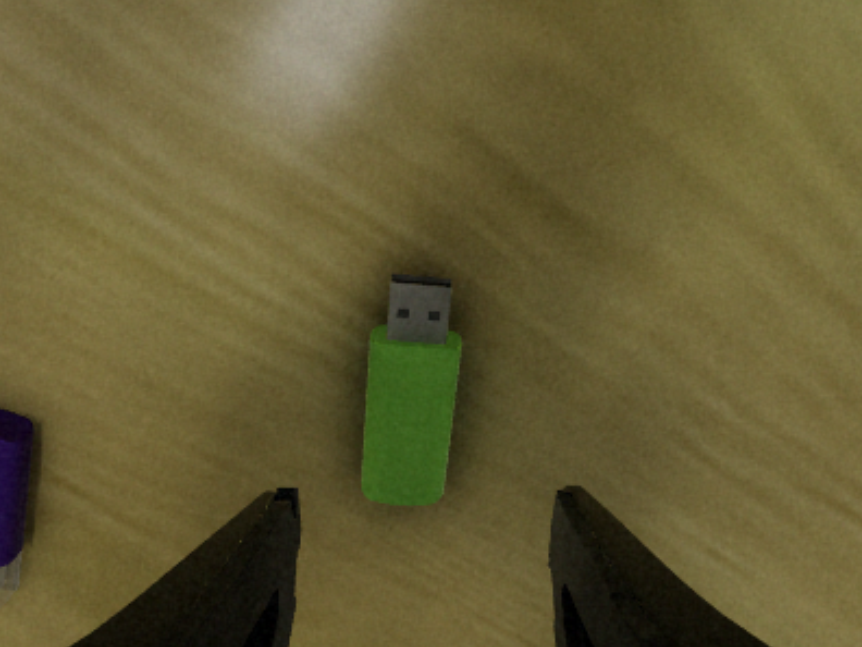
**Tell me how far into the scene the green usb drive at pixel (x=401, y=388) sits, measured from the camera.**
Around 0.120 meters.

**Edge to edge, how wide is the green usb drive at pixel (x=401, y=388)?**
0.018 meters, roughly.

